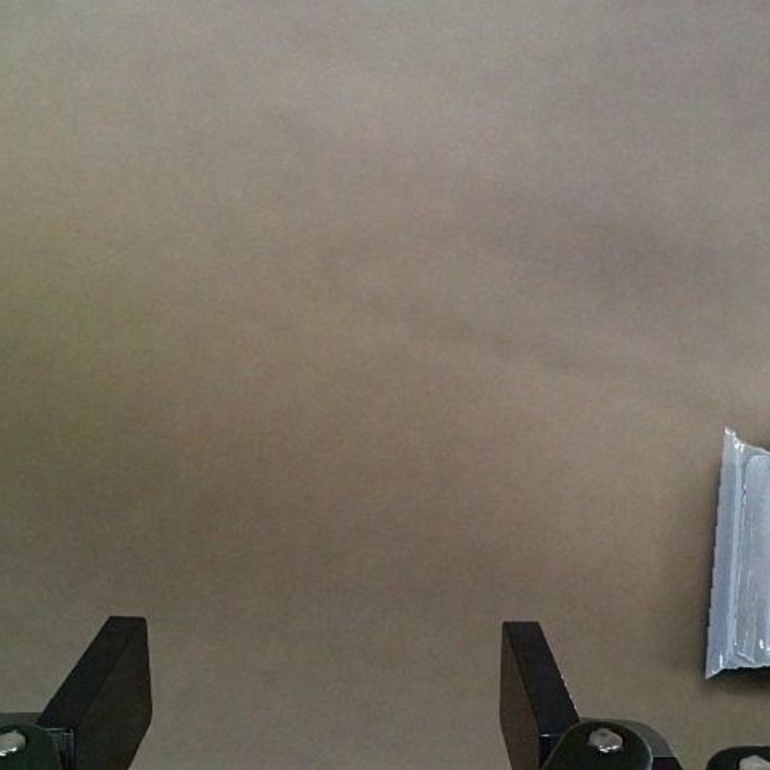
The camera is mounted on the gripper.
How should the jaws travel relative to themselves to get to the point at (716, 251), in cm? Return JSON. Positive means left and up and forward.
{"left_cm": -15.0, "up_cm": 8.3, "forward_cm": 19.2}
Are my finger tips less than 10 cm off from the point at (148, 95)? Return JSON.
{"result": false}
